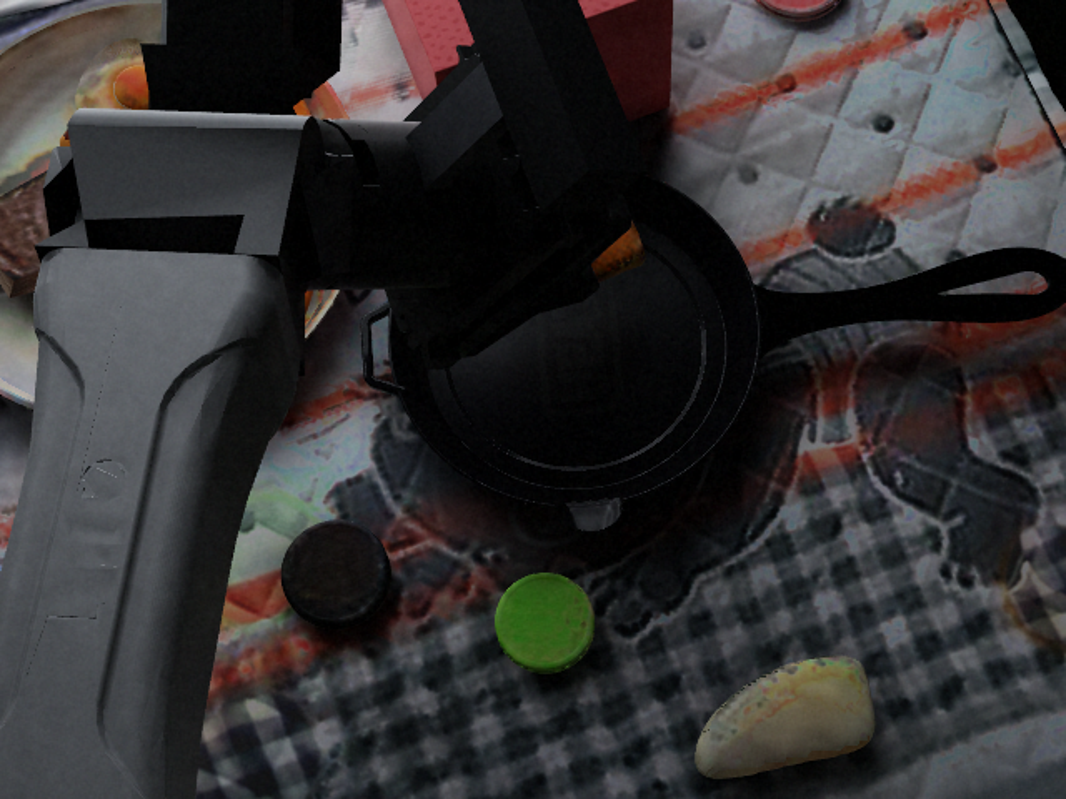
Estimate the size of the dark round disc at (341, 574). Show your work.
True span ≈ 4.4 cm
Endpoints: (281, 574), (391, 574)
Apparent span = 391 - 281 = 110 px
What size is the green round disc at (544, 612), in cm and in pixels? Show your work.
True span ≈ 4.1 cm
Endpoints: (544, 572), (544, 674)
Apparent span = 674 - 572 = 102 px
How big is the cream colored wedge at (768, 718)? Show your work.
True span ≈ 6.7 cm
Endpoints: (701, 733), (871, 696)
Apparent span = sqrt((871 - 701)^2 + (733 - 696)^2) = 174 px
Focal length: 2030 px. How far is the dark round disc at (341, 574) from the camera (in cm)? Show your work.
Depth = focal length * true span / apparent span = 2030 * 4.4 / 110 = 81.2 cm
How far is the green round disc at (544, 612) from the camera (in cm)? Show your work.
Depth = focal length * true span / apparent span = 2030 * 4.1 / 102 = 81.6 cm
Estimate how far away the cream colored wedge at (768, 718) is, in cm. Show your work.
Depth = focal length * true span / apparent span = 2030 * 6.7 / 174 = 78.2 cm
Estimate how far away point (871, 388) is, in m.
0.837
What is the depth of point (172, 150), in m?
0.561
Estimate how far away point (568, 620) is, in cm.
80.2
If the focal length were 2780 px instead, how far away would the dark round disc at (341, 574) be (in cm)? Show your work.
Depth = focal length * true span / apparent span = 2780 * 4.4 / 110 = 111.2 cm
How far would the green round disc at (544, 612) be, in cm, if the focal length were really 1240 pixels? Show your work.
Depth = focal length * true span / apparent span = 1240 * 4.1 / 102 = 49.8 cm
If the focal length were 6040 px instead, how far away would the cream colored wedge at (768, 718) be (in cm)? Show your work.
Depth = focal length * true span / apparent span = 6040 * 6.7 / 174 = 232.6 cm
